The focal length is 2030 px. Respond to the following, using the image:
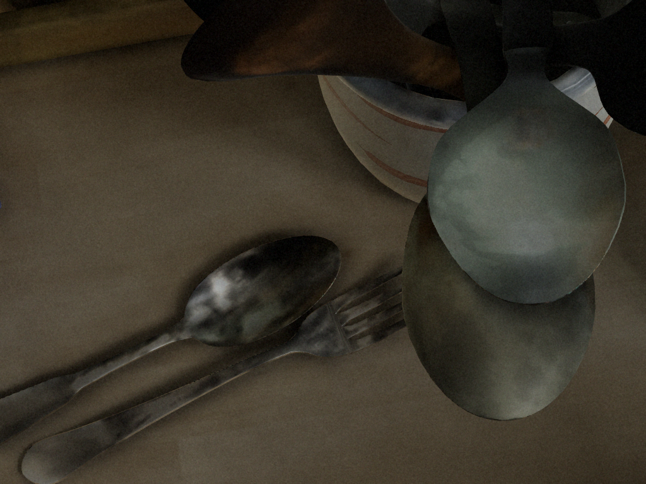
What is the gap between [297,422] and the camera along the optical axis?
2.929ft

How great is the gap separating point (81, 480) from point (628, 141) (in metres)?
0.286

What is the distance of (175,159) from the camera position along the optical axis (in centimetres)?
92.1

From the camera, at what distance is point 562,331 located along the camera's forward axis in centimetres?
67.1

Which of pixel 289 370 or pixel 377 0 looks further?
pixel 289 370

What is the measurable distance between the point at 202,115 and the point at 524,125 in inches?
10.28

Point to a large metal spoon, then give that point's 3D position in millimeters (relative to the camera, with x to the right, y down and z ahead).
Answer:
(525,207), at (68, -12, 678)

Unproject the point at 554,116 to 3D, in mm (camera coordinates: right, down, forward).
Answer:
(79, -43, 694)

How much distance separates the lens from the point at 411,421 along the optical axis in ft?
2.917

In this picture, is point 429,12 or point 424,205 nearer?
point 424,205

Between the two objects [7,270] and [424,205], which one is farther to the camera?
[7,270]

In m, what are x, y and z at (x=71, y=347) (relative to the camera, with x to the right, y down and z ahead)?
(-0.112, 0.047, 0.907)

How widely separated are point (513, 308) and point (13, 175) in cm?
33.3

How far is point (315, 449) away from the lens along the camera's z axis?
35.02 inches

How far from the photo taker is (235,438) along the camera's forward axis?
893 millimetres

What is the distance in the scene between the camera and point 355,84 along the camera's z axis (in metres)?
0.741

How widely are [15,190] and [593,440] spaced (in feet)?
0.928

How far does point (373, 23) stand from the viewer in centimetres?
68.5

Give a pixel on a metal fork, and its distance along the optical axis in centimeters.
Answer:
[67,452], 89.4 centimeters
